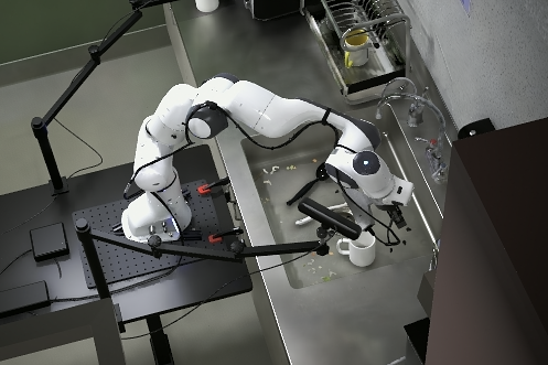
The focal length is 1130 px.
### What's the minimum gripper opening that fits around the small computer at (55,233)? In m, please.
About 0.12 metres.

